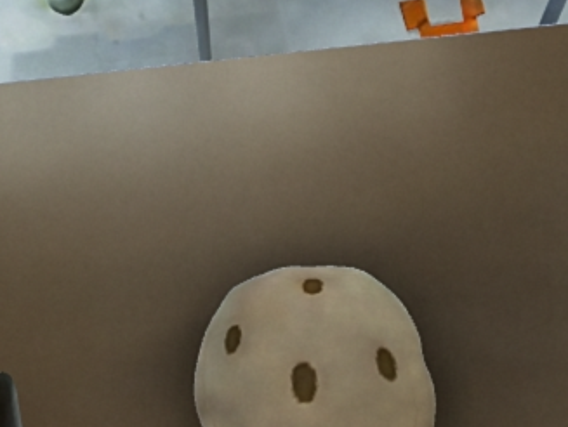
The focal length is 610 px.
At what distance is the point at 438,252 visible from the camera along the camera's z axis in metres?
0.154

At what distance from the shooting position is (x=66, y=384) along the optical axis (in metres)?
0.144

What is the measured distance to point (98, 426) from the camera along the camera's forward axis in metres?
0.139

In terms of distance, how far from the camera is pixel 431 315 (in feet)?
0.481

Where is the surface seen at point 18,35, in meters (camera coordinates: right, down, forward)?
(-0.498, -0.323, 1.249)

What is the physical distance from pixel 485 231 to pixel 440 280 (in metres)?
0.018

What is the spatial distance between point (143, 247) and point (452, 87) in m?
0.094

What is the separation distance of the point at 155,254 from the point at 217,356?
1.90 inches

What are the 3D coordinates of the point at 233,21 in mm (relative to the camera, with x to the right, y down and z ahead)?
(-93, -353, 1248)

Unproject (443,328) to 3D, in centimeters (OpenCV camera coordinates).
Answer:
(3.9, 2.8, 14.5)

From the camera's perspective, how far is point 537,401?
0.448ft

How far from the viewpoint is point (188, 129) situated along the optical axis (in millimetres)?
172

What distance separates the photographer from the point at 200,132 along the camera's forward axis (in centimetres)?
17.1

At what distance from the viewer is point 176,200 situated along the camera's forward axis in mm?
163

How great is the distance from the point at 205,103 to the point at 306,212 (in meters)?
0.043

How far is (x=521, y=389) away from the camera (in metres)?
0.138
